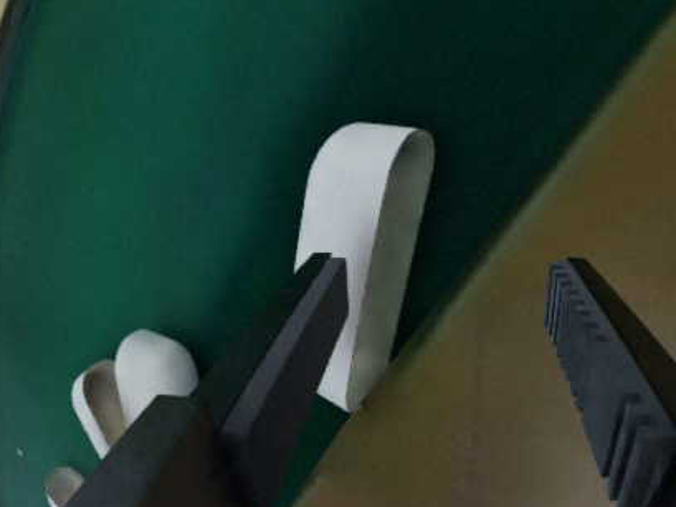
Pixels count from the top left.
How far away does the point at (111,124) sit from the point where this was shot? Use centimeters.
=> 27.1 cm
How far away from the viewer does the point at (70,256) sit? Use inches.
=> 12.3 in
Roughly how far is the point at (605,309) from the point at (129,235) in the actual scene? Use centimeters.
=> 26.4 cm
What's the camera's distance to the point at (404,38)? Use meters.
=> 0.186 m
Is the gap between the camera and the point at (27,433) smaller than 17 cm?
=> no
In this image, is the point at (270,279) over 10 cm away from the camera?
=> yes
